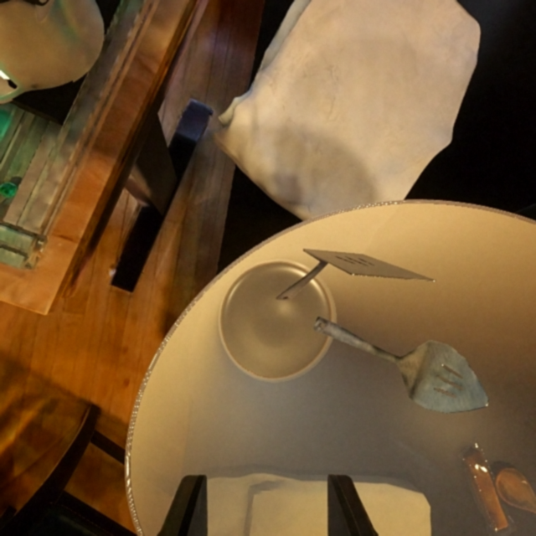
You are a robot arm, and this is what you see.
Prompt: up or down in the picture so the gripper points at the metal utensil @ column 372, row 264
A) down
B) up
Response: B

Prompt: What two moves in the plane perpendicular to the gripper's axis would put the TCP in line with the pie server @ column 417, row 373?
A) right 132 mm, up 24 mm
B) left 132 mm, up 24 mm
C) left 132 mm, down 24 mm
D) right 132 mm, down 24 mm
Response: D

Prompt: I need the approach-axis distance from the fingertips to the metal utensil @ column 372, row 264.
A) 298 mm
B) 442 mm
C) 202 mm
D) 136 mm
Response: D

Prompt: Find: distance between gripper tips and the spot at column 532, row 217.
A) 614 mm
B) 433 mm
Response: B

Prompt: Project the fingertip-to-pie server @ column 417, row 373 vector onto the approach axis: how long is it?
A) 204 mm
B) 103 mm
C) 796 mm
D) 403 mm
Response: A

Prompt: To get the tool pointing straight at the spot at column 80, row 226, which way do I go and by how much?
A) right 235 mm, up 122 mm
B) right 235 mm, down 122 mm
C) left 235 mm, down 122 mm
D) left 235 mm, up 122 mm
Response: D

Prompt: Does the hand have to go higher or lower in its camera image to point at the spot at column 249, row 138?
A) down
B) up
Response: B

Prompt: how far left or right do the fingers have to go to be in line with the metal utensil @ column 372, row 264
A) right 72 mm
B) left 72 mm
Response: A

